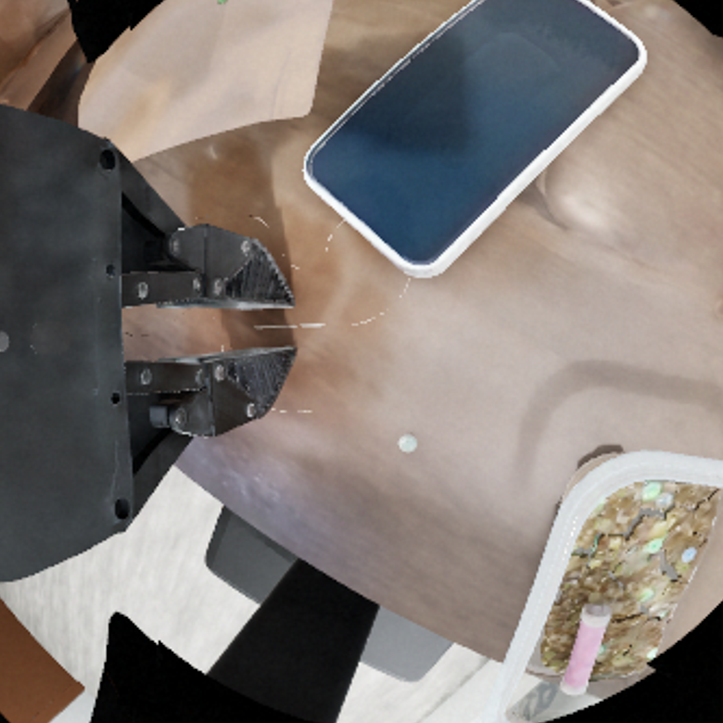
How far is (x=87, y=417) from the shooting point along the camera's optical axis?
7.0cm

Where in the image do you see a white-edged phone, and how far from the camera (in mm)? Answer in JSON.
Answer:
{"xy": [470, 105], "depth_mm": 159}

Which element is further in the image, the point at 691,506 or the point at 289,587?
the point at 289,587

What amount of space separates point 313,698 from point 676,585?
410 millimetres

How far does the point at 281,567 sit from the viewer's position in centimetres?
83.9

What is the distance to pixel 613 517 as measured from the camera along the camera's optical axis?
161mm

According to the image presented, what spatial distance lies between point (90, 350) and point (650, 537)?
0.21 m

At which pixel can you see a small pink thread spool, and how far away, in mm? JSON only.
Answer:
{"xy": [578, 654], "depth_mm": 159}

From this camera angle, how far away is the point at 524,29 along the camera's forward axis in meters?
0.15

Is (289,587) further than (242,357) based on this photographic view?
Yes

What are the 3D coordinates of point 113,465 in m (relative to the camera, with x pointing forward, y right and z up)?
(0.075, -0.049, -0.020)

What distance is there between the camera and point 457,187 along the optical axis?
0.16 m

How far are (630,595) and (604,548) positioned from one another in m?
0.03

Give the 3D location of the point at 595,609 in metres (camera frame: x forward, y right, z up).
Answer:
(0.162, 0.105, -0.117)

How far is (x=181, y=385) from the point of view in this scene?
0.386 feet

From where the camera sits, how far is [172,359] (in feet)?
0.45

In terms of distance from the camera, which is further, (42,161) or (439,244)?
(439,244)

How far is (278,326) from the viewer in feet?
0.66

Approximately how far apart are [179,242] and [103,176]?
0.150 feet
